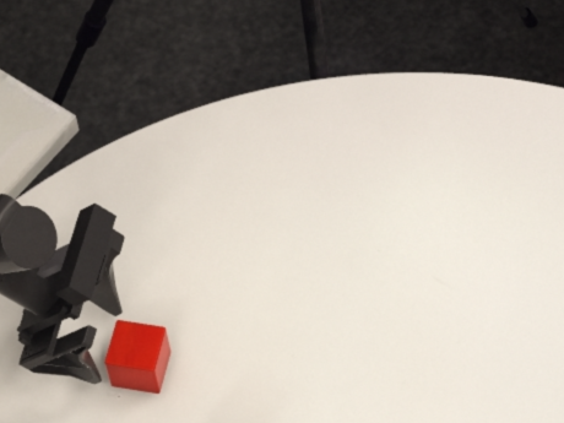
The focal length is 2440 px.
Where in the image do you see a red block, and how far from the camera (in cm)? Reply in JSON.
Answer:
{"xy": [141, 357], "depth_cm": 234.6}

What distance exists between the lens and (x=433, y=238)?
8.054 ft

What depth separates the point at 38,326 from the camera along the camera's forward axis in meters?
2.289

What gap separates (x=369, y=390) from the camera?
2366mm

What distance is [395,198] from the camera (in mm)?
2484

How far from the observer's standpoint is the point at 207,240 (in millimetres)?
2472

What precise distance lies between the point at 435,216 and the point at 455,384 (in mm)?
194

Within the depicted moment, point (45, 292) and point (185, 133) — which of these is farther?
point (185, 133)

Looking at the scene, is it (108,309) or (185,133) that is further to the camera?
(185,133)

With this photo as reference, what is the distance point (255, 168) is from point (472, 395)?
0.346m

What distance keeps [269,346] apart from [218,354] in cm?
5.0

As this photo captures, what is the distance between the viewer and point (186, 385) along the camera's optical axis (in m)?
2.383

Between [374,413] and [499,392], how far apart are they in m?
0.122

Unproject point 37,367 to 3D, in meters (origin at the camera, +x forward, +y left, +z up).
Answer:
(2.320, 0.232, -0.148)

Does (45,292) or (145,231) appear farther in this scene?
(145,231)

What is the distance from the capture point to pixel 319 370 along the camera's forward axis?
238.2 cm

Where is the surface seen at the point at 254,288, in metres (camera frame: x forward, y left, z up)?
(2.437, 0.028, -0.077)

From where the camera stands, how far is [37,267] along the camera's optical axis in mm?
2187
